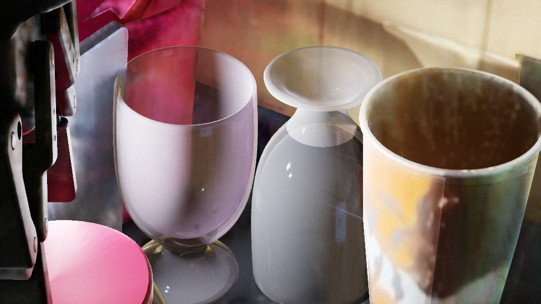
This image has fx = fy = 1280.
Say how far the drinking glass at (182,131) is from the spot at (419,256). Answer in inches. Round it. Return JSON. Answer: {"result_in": 5}
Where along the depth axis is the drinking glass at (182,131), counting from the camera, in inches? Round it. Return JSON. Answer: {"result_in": 23}
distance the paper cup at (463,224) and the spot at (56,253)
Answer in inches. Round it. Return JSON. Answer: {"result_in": 7}
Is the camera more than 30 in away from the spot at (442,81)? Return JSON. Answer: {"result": false}
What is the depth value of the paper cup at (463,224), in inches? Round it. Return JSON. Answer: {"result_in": 22}
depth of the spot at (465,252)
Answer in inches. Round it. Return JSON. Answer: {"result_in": 23}
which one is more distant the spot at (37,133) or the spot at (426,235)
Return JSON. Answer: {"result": "spot at (426,235)"}
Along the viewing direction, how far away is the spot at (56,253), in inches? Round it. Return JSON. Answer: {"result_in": 20}
